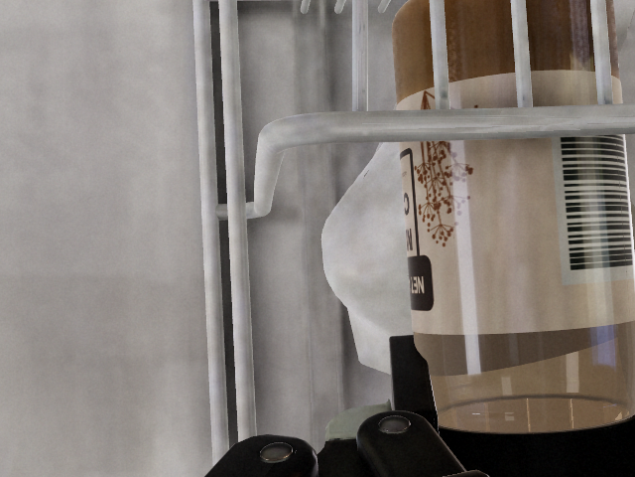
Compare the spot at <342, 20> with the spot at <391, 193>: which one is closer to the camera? the spot at <391, 193>
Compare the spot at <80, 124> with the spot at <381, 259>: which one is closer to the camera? the spot at <381, 259>
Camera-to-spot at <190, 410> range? 0.233 metres
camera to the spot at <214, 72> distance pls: 0.241 metres
